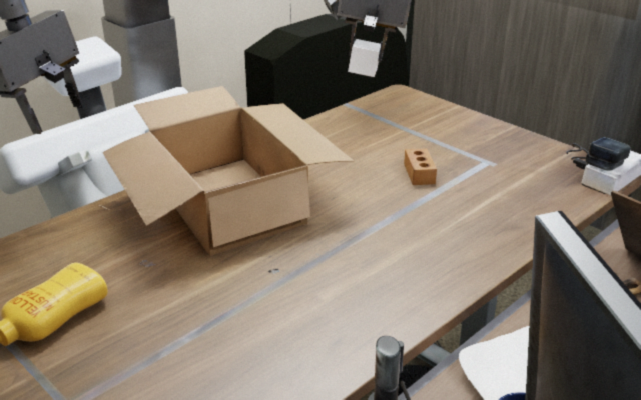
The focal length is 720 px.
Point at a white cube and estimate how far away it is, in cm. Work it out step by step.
Pixel: (365, 62)
Endpoints: (361, 74), (367, 41)
Size in the image = √((367 − 361)² + (74 − 41)²) = 34 px
Real size ≈ 8.6 cm
Depth = focal length × real size / size in the image = 720 × 8.6 / 34 = 182.1 cm
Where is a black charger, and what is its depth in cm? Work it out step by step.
Pixel: (609, 154)
Endpoints: (590, 144), (628, 156)
Size in the image = √((628 − 590)² + (156 − 144)²) = 40 px
Real size ≈ 8.0 cm
Depth = focal length × real size / size in the image = 720 × 8.0 / 40 = 144.0 cm
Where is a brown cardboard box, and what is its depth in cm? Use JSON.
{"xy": [241, 163], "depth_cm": 161.2}
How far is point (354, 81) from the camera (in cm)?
306.1
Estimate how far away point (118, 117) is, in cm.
180.9
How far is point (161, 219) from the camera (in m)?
1.423
